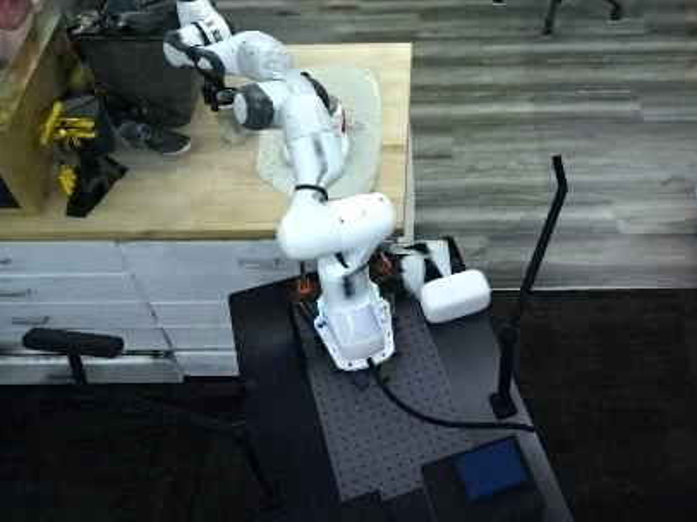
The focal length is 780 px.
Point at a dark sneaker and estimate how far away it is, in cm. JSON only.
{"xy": [151, 139], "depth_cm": 227.0}
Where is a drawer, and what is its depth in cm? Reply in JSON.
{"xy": [90, 287], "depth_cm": 231.9}
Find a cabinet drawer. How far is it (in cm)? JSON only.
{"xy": [2, 260], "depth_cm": 221.9}
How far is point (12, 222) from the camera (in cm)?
214.5
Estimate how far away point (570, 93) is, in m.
3.742
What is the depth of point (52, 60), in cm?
222.0
